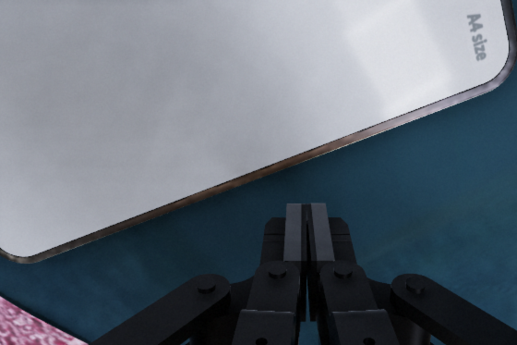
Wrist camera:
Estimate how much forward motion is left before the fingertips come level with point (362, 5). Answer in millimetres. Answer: around 29 millimeters
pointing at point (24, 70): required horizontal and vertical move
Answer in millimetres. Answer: 99 millimeters to the left / 51 millimeters up
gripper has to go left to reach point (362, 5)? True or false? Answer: false
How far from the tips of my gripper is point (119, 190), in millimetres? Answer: around 79 millimeters
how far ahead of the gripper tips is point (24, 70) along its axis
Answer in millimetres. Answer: around 28 millimeters
